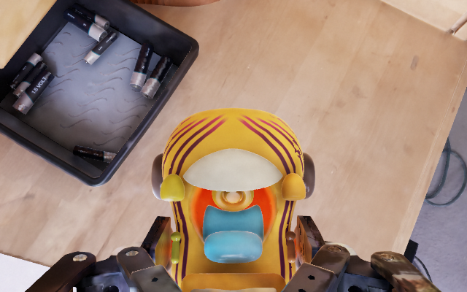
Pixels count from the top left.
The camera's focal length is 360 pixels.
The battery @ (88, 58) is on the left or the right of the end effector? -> Left, judging by the image.
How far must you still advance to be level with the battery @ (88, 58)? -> Close to 20.8 cm.
